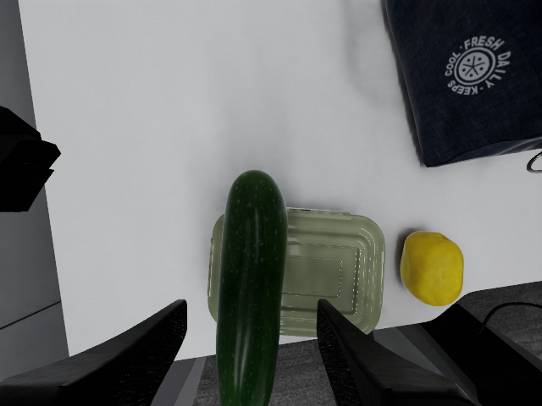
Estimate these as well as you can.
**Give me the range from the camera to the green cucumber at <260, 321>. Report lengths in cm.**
The depth is 11.7 centimetres.

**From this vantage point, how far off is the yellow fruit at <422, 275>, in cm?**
I'd say 17.6 centimetres.

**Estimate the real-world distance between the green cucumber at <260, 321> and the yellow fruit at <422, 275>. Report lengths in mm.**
Straight line: 155 millimetres.

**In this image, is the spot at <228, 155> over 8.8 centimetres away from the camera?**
Yes.

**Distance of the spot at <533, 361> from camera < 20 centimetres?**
No.

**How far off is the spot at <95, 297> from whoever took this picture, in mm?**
Looks like 214 millimetres.

